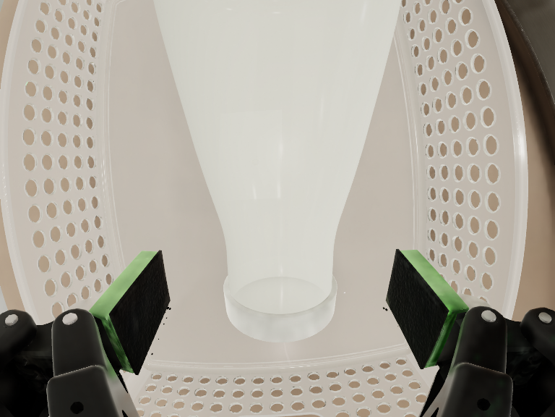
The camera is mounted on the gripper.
> Is the surface at (x=57, y=49) positioned to the left or right of the gripper in this frame? Return JSON.
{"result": "left"}
> If the end effector should aim straight at the surface at (x=316, y=405), what in-plane move is needed? (in m) Return JSON. Use signs: + is left and up.
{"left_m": -0.030, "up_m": -0.142}
> With 0.05 m more along my pointing direction, would I still be short of the surface at (x=316, y=405)? Return JSON.
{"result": false}
> In this image, is the surface at (x=538, y=156) less than 0.5 m from the tips of the fingers? Return JSON.
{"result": true}
> Compute the distance along the gripper's forward axis from the finger tips to the surface at (x=57, y=49). (in m) Return JSON.
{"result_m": 0.023}
> on the wrist cam picture how far up or down is the surface at (x=57, y=49) from where the fingers aim
(in m) Return JSON. Use signs: + is up.
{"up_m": 0.103}
